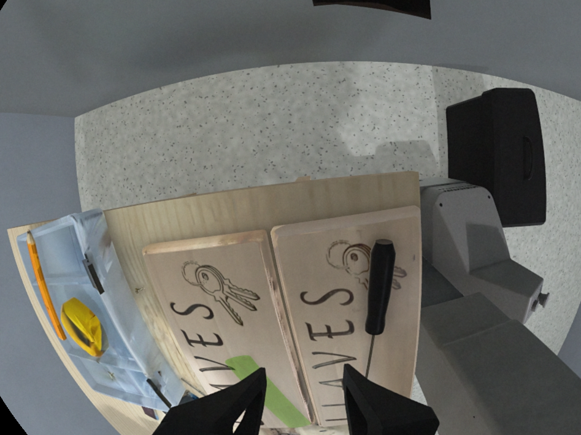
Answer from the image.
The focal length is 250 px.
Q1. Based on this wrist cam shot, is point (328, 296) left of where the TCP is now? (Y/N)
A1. N

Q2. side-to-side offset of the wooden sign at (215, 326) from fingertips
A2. Left by 0.092 meters

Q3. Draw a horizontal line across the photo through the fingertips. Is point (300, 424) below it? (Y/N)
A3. Y

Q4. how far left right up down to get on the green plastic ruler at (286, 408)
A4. Left by 0.029 meters; down by 0.157 meters

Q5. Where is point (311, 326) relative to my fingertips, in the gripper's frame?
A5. Right by 0.003 meters; down by 0.016 meters; forward by 0.091 meters

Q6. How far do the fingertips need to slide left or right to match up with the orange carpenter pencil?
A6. Left by 0.346 meters

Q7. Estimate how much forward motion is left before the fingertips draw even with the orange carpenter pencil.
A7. Approximately 0.052 meters

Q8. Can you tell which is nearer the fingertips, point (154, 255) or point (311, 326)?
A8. Point (311, 326)

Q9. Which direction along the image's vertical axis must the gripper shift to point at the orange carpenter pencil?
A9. Up

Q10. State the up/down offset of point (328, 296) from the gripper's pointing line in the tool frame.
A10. Up by 0.018 meters

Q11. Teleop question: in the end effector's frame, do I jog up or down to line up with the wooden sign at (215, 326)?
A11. Down

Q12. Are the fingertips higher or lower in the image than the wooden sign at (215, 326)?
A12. Lower

